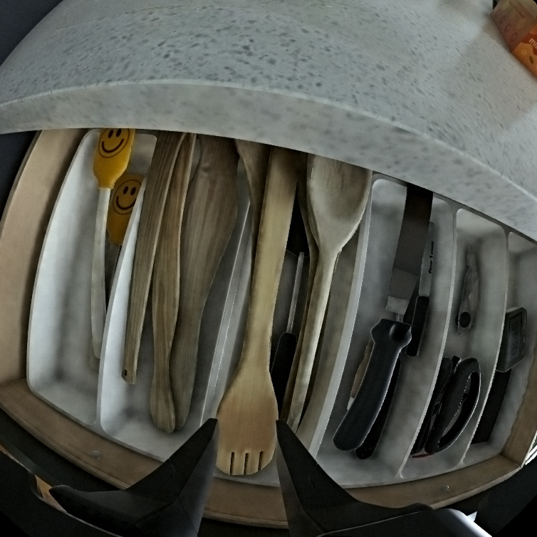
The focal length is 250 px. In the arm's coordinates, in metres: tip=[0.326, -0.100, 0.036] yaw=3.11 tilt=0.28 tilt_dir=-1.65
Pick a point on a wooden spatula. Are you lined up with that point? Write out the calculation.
Wooden spatula: pixel (252, 434)
Where the gripper would land: (250, 380)
Offset right in the picture ~ 0.001 m
Offset up in the picture ~ -0.048 m
Picture right, in the arm's axes = (cos(yaw), sin(yaw)) = (cos(3.11), sin(3.11)) = (-1.000, 0.032)
Picture up, in the arm's axes = (-sin(yaw), cos(yaw)) = (-0.032, -1.000)
Move = offset right * picture right + offset up * picture up = 0.001 * (-1.000, 0.032) + (-0.048) * (-0.032, -1.000) = (0.001, 0.048) m
Goal = tip + move = (0.326, -0.100) + (0.001, 0.048) = (0.327, -0.052) m
Length of the move = sqrt(0.001**2 + 0.048**2) = 0.048 m
Lined up (within 0.02 m)? 0.048 >= 0.02, so no
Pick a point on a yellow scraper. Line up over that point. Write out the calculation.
Yellow scraper: pixel (107, 169)
Where the gripper would land: (250, 380)
Offset right in the picture ~ -0.132 m
Offset up in the picture ~ 0.170 m
Picture right, in the arm's axes = (cos(yaw), sin(yaw)) = (cos(3.11), sin(3.11)) = (-1.000, 0.032)
Picture up, in the arm's axes = (-sin(yaw), cos(yaw)) = (-0.032, -1.000)
Move = offset right * picture right + offset up * picture up = -0.132 * (-1.000, 0.032) + 0.170 * (-0.032, -1.000) = (0.127, -0.174) m
Goal = tip + move = (0.326, -0.100) + (0.127, -0.174) = (0.453, -0.274) m
Length of the move = sqrt(0.127**2 + (-0.174)**2) = 0.215 m
Lined up before moving (within 0.02 m)? 0.215 >= 0.02, so no
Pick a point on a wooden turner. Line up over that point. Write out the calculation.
Wooden turner: pixel (161, 156)
Where the gripper would land: (250, 380)
Offset right in the picture ~ -0.074 m
Offset up in the picture ~ 0.172 m
Picture right, in the arm's axes = (cos(yaw), sin(yaw)) = (cos(3.11), sin(3.11)) = (-1.000, 0.032)
Picture up, in the arm's axes = (-sin(yaw), cos(yaw)) = (-0.032, -1.000)
Move = offset right * picture right + offset up * picture up = -0.074 * (-1.000, 0.032) + 0.172 * (-0.032, -1.000) = (0.068, -0.174) m
Goal = tip + move = (0.326, -0.100) + (0.068, -0.174) = (0.394, -0.274) m
Length of the move = sqrt(0.068**2 + (-0.174)**2) = 0.187 m
Lined up before moving (within 0.02 m)? 0.187 >= 0.02, so no
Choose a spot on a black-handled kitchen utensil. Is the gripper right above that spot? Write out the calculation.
Black-handled kitchen utensil: pixel (384, 337)
Where the gripper would land: (250, 380)
Offset right in the picture ~ 0.105 m
Offset up in the picture ~ 0.026 m
Picture right, in the arm's axes = (cos(yaw), sin(yaw)) = (cos(3.11), sin(3.11)) = (-1.000, 0.032)
Picture up, in the arm's axes = (-sin(yaw), cos(yaw)) = (-0.032, -1.000)
Move = offset right * picture right + offset up * picture up = 0.105 * (-1.000, 0.032) + 0.026 * (-0.032, -1.000) = (-0.106, -0.023) m
Goal = tip + move = (0.326, -0.100) + (-0.106, -0.023) = (0.220, -0.123) m
Length of the move = sqrt((-0.106)**2 + (-0.023)**2) = 0.108 m
Lined up (within 0.02 m)? 0.108 >= 0.02, so no
